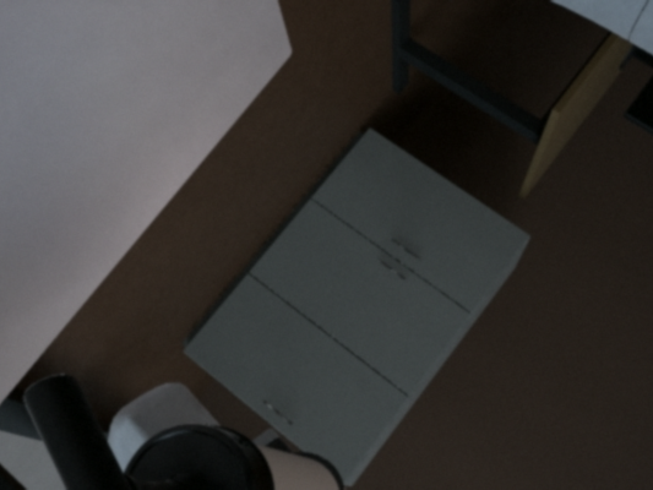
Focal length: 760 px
**How far does the camera sit from the spot at (140, 413)?**
362 millimetres

**Which is nearer in depth, the spot at (130, 464) or the spot at (195, 419)?**
the spot at (130, 464)

**Quick one: depth of the spot at (217, 451)?**
197 millimetres

